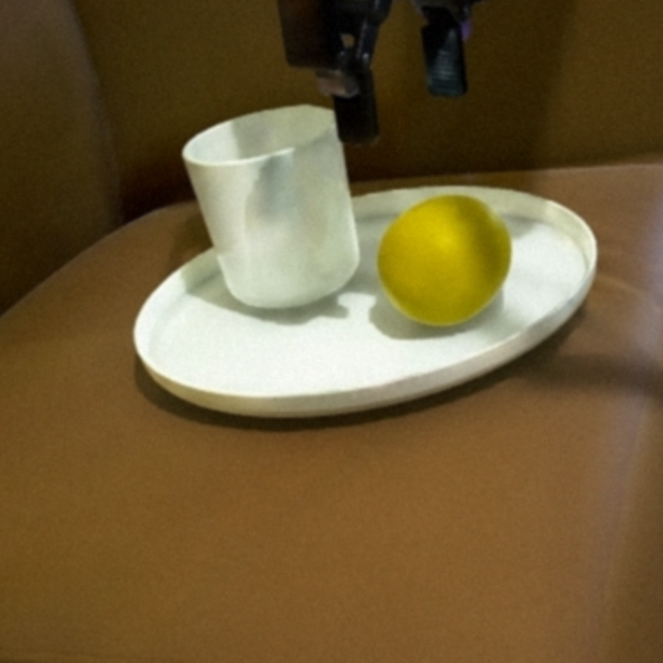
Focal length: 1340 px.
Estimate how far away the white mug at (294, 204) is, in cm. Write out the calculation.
Physical size ≈ 8.4 cm
Edge pixels: (206, 226), (348, 191)
Size in the image = √((348 - 206)² + (226 - 191)²) = 146 px
Distance = focal length × physical size / size in the image = 1340 × 8.4 / 146 = 77.1 cm
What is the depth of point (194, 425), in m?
0.69
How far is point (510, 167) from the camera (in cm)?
104.3
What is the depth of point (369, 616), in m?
0.56
